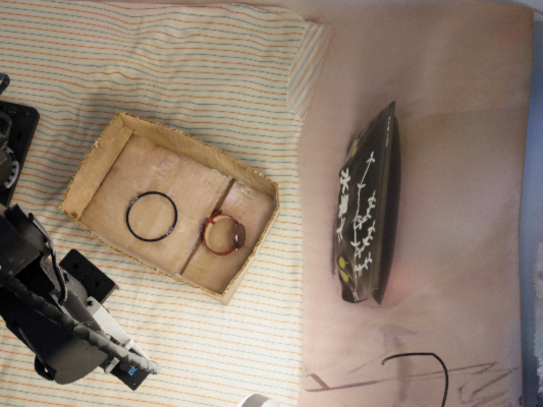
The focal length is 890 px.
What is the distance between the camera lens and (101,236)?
45.61 inches

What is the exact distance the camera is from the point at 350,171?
113.3 cm

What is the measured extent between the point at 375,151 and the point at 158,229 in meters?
0.31

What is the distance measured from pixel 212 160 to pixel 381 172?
0.794 feet

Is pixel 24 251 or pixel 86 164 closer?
pixel 24 251

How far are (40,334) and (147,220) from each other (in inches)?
18.56

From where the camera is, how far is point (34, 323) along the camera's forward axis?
733mm

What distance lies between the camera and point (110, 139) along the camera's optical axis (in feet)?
3.90

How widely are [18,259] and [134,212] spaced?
1.581 feet

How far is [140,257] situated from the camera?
115.2cm

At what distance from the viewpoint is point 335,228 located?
1149mm

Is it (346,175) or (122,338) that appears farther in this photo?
(346,175)

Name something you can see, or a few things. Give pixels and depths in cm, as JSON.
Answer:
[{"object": "black snack bag", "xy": [356, 209], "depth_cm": 109.8}, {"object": "brown cardboard box", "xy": [146, 160], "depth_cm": 121.5}, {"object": "wristwatch", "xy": [236, 243], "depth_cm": 114.4}]

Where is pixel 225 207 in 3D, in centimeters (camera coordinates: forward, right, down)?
(118.7, -6.1, 0.5)

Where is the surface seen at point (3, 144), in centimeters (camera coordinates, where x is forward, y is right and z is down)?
(111.8, -33.6, -7.3)

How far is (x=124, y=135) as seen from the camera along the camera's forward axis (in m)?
1.22

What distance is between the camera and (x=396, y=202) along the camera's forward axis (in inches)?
44.12
